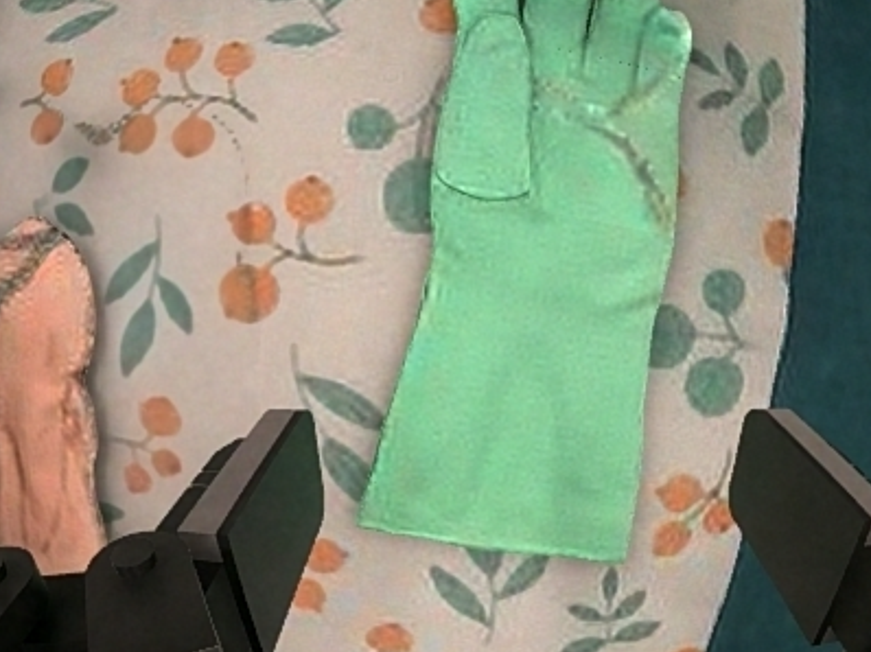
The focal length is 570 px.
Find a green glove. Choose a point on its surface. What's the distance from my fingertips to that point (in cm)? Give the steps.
Where the fingertips would meet: pixel (533, 455), depth ≈ 9.8 cm
Green glove: pixel (570, 152), depth ≈ 22.9 cm
Ahead = object depth − fingertip depth = 22.9 − 9.8 = 13.1 cm
Right of the fingertips ≈ 3.1 cm
Down from the fingertips ≈ -11.5 cm
Straight-line distance = √(ahead² + right² + down²) = √(13.1² + 3.1² + (-11.5)²) = 17.7 cm
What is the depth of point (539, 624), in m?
0.285
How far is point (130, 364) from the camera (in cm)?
24.8
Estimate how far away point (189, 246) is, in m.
0.238
